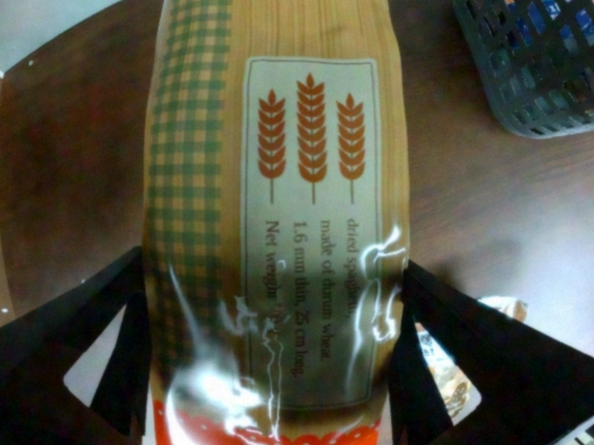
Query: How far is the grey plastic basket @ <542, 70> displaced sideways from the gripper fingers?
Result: Right by 32.3 centimeters
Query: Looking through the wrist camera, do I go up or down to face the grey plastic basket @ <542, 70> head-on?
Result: Up
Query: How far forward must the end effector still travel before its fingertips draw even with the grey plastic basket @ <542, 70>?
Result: Roughly 22.0 centimeters
